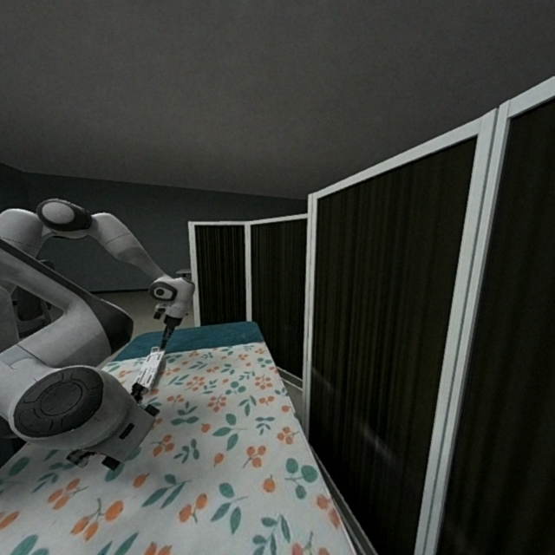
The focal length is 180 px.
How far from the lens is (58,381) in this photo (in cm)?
21.6

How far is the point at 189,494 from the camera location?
379 mm

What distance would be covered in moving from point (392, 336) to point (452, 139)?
0.514 meters

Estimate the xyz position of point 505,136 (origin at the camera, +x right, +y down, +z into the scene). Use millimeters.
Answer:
(413, -256, 331)

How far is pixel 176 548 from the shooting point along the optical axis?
31.1 centimetres

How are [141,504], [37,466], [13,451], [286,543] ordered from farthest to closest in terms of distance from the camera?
[13,451], [37,466], [141,504], [286,543]

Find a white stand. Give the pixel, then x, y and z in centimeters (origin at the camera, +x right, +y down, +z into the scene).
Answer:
(157, 354), at (-54.1, 34.6, 82.1)

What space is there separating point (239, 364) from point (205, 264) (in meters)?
1.261

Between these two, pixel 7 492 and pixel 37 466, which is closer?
pixel 7 492

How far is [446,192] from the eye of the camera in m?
0.425

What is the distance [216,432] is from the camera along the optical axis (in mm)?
509

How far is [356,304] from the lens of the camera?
67.8 cm

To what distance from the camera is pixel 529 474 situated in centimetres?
31.8

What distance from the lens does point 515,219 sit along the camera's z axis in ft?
1.065

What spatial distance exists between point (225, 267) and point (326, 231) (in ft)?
4.080

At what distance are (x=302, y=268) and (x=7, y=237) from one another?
4.380ft

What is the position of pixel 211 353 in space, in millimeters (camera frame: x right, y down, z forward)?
(-326, 373, 897)

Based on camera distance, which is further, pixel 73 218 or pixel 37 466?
pixel 73 218
